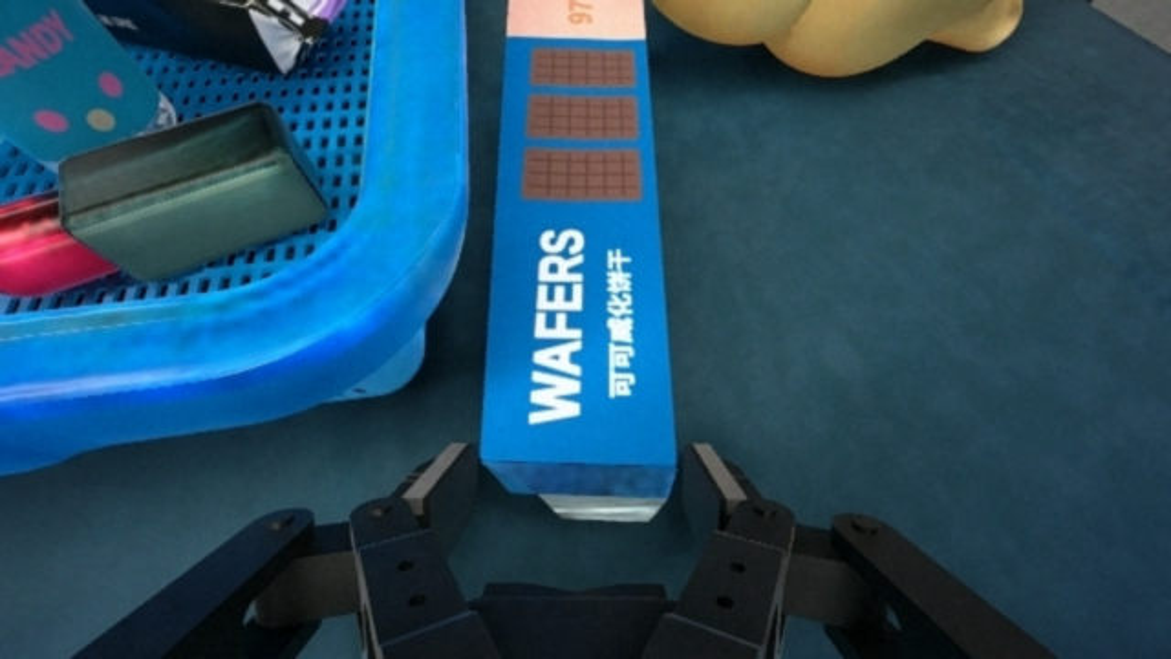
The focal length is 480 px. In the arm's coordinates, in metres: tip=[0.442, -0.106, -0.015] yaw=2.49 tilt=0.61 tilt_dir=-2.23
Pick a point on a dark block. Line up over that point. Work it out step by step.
Dark block: at (163, 209)
Where the gripper would land: (579, 476)
Offset right in the picture ≈ -0.137 m
Offset up in the picture ≈ 0.078 m
Picture right, in the arm's axes = (cos(yaw), sin(yaw)) = (cos(2.49), sin(2.49)) = (-0.795, 0.606)
Picture up, in the arm's axes = (-sin(yaw), cos(yaw)) = (-0.606, -0.795)
Move = offset right · picture right + offset up · picture up = -0.137 · (-0.795, 0.606) + 0.078 · (-0.606, -0.795) = (0.062, -0.145) m
New position = tip + move = (0.442, -0.106) + (0.062, -0.145) = (0.504, -0.251) m
Length of the move = √(0.062² + (-0.145)²) = 0.158 m
Lined up already (within 0.02 m)? 0.158 ≥ 0.02, so no
